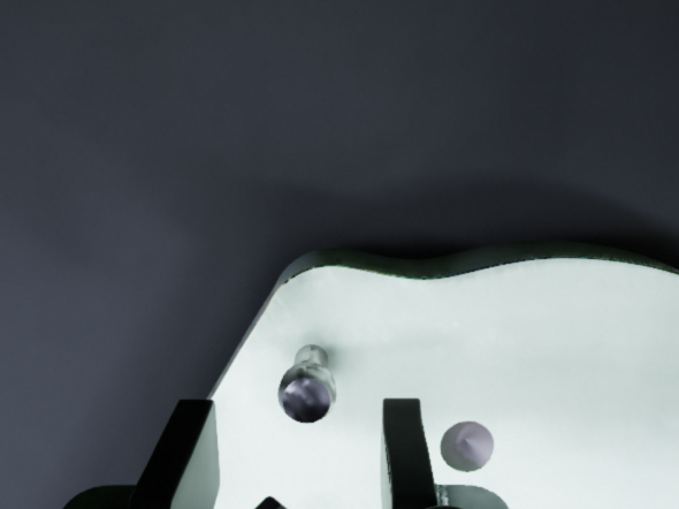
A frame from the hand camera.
Pixel (349, 411) — depth?
A. 176 mm B. 351 mm C. 699 mm D. 1394 mm
A.

Which is farther away in this picture, pixel (483, 291) or pixel (154, 397)?
A. pixel (154, 397) B. pixel (483, 291)
A.

In the actual world, pixel (31, 296) is how far from pixel (253, 212)?
A. 63 mm B. 128 mm
A.

